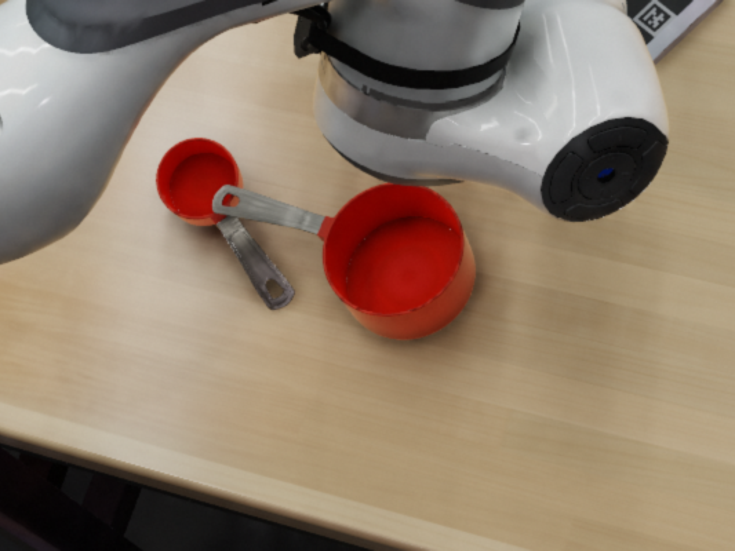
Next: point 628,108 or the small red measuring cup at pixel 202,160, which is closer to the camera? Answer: point 628,108
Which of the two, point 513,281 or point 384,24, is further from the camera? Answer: point 513,281
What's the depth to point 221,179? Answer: 1260mm
